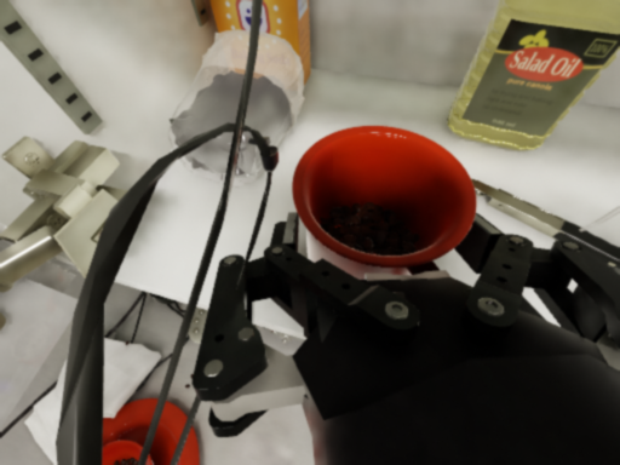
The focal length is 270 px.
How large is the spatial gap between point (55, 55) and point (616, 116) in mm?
474

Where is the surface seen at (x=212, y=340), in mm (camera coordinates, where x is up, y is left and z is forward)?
(-31, 28, 78)

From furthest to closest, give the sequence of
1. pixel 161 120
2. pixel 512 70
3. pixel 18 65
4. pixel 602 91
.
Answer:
pixel 602 91 > pixel 161 120 > pixel 512 70 > pixel 18 65

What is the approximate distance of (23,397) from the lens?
0.60 metres

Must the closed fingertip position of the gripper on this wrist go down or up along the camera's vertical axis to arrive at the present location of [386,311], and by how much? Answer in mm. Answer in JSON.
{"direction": "down", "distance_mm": 35}

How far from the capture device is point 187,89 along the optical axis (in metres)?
0.27

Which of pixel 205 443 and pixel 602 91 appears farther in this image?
pixel 205 443

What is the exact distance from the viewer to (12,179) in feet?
0.50

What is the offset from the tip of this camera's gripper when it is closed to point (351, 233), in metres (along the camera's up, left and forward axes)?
(-0.014, 0.007, 0.020)

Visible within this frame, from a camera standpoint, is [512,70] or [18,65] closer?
[18,65]

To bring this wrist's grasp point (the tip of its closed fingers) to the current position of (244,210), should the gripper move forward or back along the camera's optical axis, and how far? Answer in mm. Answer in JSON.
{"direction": "forward", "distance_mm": 55}

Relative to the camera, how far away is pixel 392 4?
0.26m

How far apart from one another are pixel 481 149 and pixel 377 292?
0.24 metres

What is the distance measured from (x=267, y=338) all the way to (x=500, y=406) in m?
0.67

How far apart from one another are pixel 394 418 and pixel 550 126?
0.28m

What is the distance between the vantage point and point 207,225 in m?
0.22

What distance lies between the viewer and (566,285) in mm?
114

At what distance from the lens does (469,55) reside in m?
0.28

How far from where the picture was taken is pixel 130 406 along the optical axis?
0.57 metres

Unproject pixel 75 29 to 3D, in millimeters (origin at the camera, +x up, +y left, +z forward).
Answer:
(125, 144, 167)

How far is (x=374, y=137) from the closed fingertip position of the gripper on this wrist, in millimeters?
45

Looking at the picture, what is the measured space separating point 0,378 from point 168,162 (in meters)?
0.21

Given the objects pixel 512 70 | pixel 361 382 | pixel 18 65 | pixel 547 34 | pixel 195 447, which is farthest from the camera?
pixel 195 447

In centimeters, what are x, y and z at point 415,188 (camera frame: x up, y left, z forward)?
(2.8, -6.7, 17.3)

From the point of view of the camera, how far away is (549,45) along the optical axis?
0.600ft

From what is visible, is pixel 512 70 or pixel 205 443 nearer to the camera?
pixel 512 70

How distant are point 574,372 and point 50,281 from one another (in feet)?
0.94
